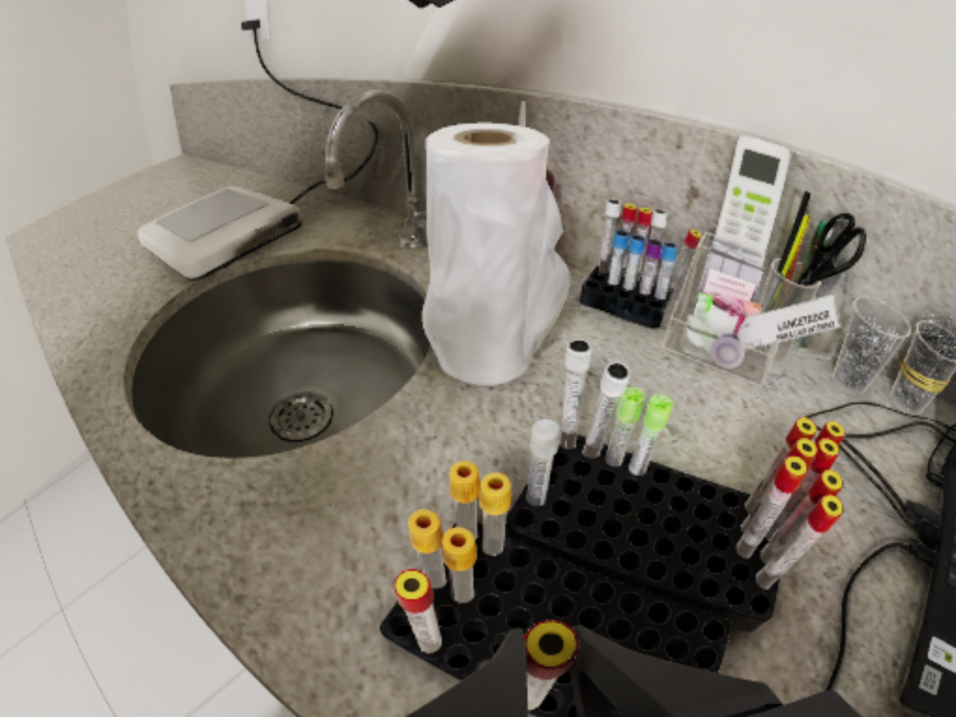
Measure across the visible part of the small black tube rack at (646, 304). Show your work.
Physical size: about 9.5 cm
Edges: (583, 281), (667, 308)
Apparent size = sqrt((667 - 583)^2 + (308 - 281)^2) = 88 px
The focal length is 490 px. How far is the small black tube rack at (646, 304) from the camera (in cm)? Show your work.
Distance = focal length * physical size / apparent size = 490 * 9.5 / 88 = 52.9 cm
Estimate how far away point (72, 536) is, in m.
1.020
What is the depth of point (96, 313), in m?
0.491
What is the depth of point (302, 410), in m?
0.562
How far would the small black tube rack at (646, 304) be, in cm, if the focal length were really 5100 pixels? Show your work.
Distance = focal length * physical size / apparent size = 5100 * 9.5 / 88 = 550.6 cm
